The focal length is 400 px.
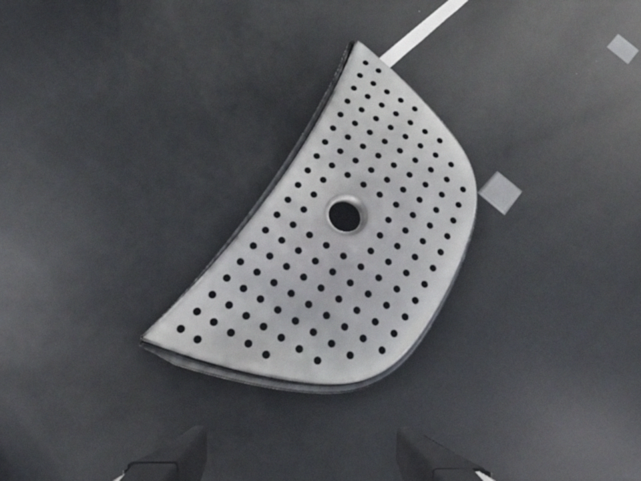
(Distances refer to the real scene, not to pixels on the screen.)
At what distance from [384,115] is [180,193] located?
0.373 ft

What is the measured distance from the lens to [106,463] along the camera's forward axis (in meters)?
0.166

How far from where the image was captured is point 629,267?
0.819 ft

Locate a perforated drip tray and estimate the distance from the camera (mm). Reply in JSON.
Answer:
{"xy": [373, 222], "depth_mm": 189}

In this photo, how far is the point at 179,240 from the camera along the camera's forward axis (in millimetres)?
200

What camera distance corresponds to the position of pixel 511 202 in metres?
0.247

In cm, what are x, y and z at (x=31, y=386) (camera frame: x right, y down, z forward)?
(-12.8, 6.4, 16.9)

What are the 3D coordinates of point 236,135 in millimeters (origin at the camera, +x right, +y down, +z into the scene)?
(-48, -60, 224)

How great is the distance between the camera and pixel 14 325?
0.174 m

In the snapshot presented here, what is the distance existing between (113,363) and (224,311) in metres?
0.063

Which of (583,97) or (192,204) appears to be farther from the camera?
(583,97)

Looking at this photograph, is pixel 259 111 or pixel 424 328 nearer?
pixel 424 328

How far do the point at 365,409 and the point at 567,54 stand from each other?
280 millimetres

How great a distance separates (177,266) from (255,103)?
0.105 m

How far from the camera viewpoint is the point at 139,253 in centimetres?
19.4

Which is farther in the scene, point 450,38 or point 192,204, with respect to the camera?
point 450,38

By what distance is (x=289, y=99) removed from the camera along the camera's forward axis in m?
0.238

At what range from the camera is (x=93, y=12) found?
0.750ft
